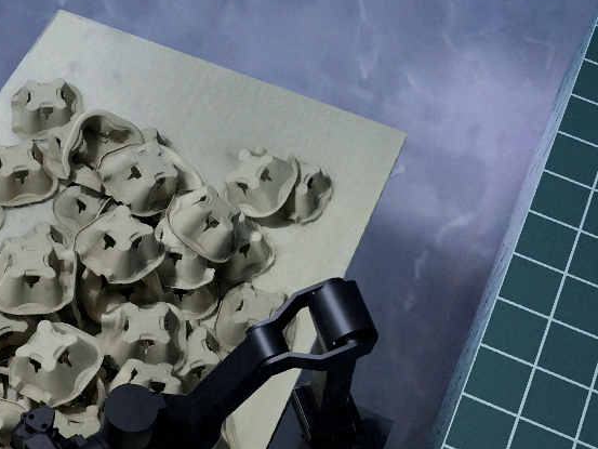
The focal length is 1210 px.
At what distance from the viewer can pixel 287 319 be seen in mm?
1301

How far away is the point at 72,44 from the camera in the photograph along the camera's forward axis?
1.93m

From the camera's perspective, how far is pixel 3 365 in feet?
5.28

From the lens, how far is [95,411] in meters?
1.51

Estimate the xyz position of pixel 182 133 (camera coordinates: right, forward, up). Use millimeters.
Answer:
(-179, 1857, 140)

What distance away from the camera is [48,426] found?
4.321ft

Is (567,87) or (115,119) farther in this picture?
(567,87)

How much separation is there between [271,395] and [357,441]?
0.17 meters

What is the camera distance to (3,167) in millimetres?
1730

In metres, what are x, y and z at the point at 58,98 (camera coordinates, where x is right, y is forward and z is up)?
(-0.360, 1.810, 0.188)

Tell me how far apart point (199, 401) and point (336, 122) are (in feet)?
2.25

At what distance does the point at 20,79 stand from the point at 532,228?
95.3cm

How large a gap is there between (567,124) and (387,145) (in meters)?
0.61

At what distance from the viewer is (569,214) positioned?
7.349ft

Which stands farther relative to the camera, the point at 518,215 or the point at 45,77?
the point at 518,215

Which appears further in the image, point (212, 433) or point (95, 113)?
point (95, 113)

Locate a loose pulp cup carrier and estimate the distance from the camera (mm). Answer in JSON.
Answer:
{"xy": [286, 166], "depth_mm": 1764}

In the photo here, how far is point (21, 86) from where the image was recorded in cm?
187.4
